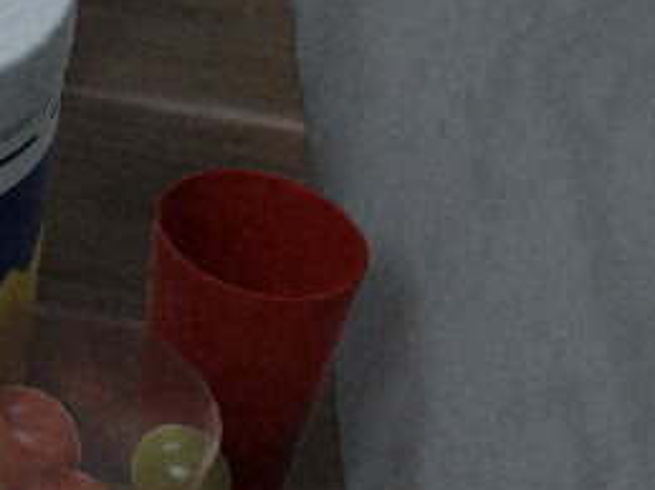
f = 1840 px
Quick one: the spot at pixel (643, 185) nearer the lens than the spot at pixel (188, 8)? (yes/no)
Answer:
Yes.
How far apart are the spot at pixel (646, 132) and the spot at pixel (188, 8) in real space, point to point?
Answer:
Around 22.1 inches.
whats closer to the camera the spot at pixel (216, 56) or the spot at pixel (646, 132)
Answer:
The spot at pixel (646, 132).
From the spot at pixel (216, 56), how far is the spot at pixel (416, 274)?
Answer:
Around 12.6 inches.
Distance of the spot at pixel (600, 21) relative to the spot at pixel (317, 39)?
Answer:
Around 17.5 inches.
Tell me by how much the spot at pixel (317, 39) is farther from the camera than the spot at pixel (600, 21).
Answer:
Around 17.1 inches.
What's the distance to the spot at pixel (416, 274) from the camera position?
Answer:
Around 27.2 inches.
